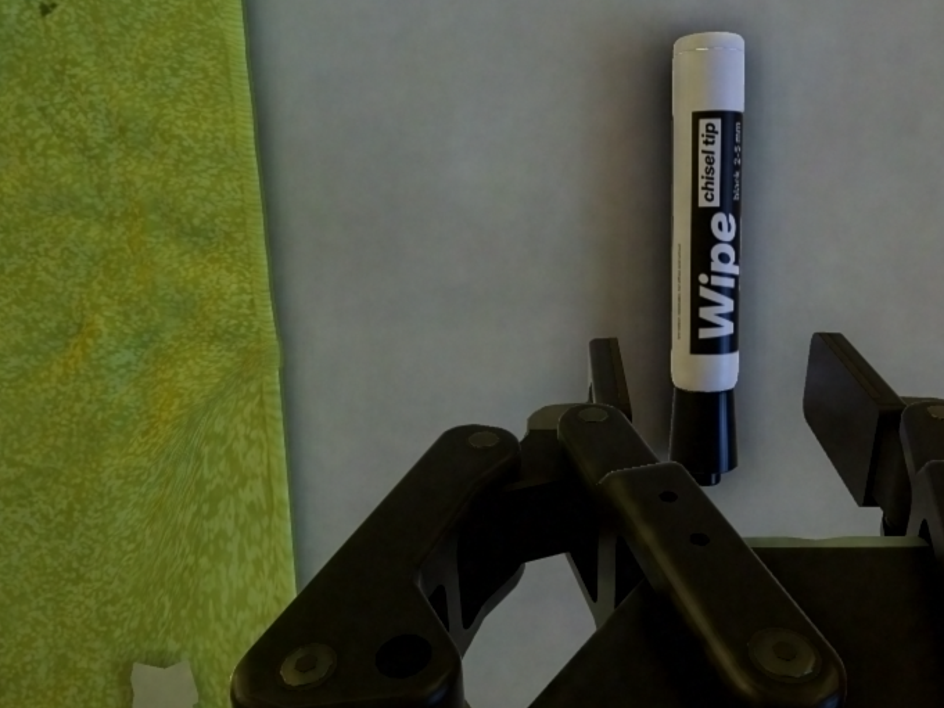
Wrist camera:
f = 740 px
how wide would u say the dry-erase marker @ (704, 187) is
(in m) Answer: ~0.018 m
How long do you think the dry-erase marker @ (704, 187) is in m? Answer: ~0.092 m
